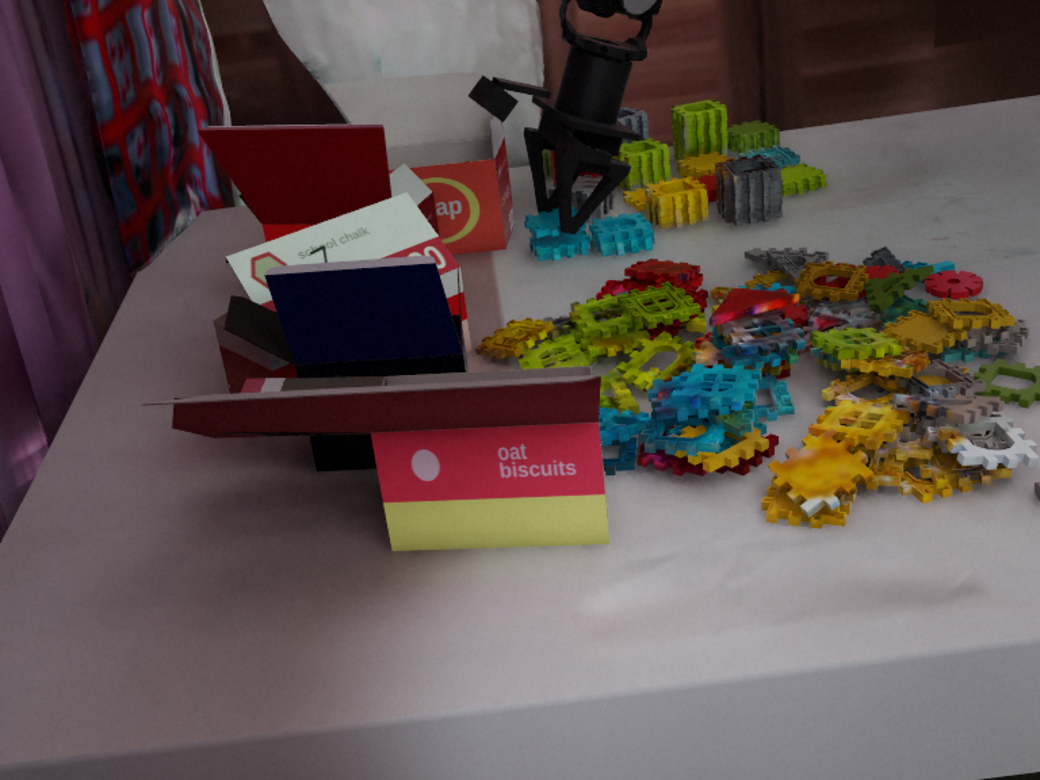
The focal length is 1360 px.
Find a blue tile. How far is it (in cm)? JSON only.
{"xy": [733, 397], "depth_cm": 85.7}
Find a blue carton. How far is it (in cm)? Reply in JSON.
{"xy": [413, 322], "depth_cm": 87.8}
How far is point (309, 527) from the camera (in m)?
0.869
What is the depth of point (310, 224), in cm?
114.6
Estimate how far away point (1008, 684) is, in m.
0.705
